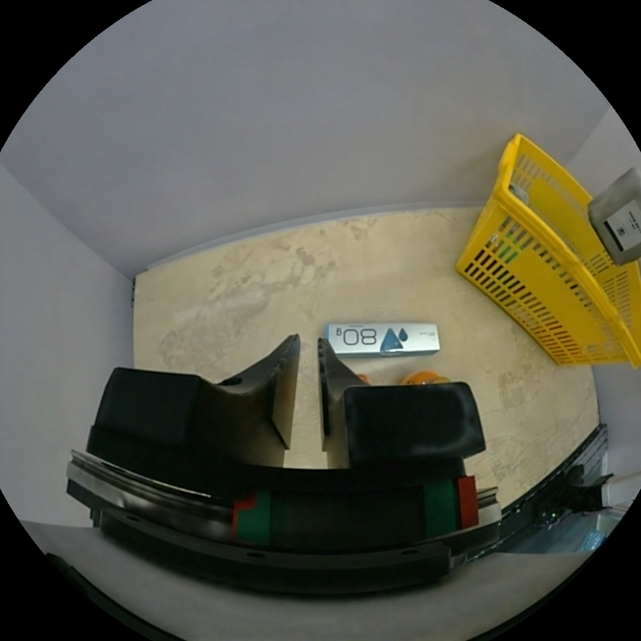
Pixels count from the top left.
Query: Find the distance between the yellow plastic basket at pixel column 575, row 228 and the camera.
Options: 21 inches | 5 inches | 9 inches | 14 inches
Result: 14 inches
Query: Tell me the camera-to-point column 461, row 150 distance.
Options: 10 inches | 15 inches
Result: 15 inches
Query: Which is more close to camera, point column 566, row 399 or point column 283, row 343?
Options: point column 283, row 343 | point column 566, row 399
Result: point column 283, row 343
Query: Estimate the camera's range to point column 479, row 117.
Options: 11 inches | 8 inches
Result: 11 inches
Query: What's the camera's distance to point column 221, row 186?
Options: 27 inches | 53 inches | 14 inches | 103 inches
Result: 14 inches
